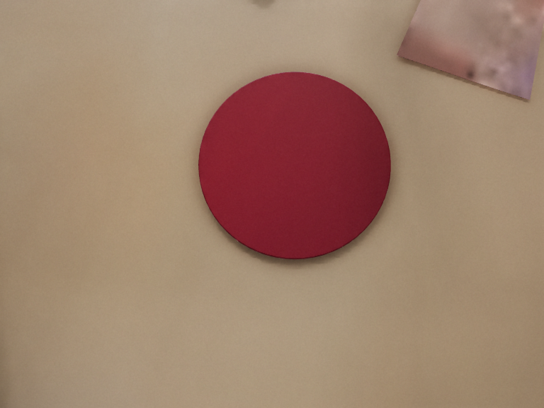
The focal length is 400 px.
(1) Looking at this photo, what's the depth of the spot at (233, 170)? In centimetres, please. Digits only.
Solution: 19.6
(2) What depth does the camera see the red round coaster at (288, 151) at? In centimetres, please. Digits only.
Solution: 19.5
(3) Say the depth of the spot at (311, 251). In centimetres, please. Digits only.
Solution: 18.9
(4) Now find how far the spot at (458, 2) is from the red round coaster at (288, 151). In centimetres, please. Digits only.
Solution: 11.4
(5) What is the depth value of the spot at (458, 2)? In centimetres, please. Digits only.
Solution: 20.0
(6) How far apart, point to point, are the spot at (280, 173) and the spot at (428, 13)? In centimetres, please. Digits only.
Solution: 10.9
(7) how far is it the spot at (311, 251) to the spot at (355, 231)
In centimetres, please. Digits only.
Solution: 2.3
